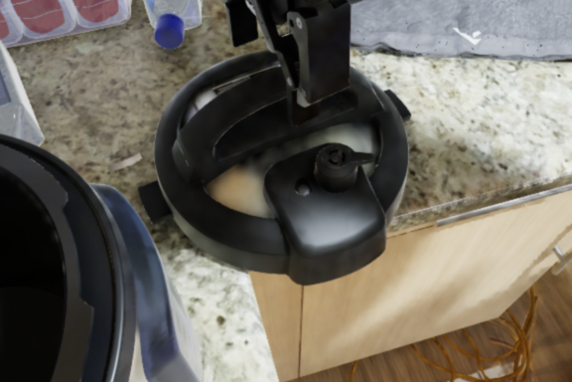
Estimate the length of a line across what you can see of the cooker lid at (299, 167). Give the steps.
True span ≈ 21.5 cm
Opposite edges: (157, 124), (401, 199)
Apparent span = sqrt((401 - 157)^2 + (199 - 124)^2) = 255 px
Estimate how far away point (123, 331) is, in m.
0.202
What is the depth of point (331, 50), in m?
0.274
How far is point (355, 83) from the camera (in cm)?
41.0
